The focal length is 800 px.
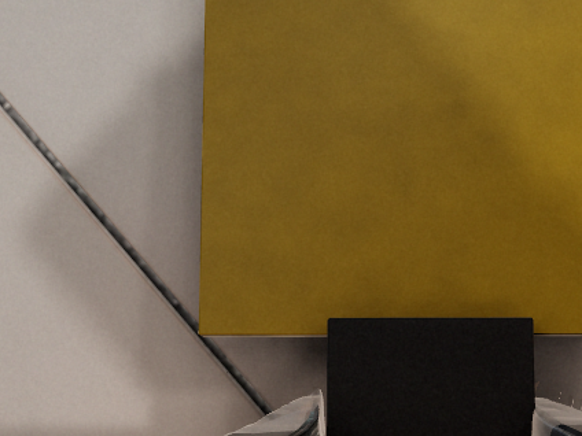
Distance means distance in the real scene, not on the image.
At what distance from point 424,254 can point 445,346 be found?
13 mm

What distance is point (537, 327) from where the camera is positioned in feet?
0.33

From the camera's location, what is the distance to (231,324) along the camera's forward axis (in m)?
0.10

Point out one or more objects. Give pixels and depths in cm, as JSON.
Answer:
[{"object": "yellow panel", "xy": [497, 85], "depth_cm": 10.8}]

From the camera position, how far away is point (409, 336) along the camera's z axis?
9.9 centimetres

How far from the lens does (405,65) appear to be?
0.361 feet

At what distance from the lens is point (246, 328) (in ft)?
0.34

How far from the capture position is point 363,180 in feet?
0.35

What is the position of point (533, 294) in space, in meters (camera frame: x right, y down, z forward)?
(0.032, 0.010, 0.102)

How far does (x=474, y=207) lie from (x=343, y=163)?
0.72 inches

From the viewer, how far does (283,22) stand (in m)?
0.11

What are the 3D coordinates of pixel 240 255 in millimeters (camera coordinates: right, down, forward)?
(-6, 5, 107)

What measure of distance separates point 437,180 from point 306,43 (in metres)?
0.03

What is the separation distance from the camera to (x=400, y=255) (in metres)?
0.10
